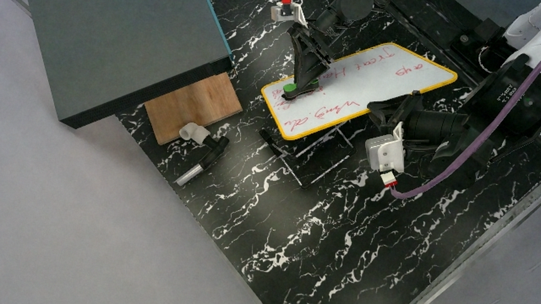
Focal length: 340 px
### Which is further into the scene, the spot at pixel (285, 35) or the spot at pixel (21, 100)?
The spot at pixel (285, 35).

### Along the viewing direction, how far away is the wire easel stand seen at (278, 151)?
0.796 meters.

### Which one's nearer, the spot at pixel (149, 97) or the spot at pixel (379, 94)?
The spot at pixel (149, 97).

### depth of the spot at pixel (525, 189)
0.754 meters.

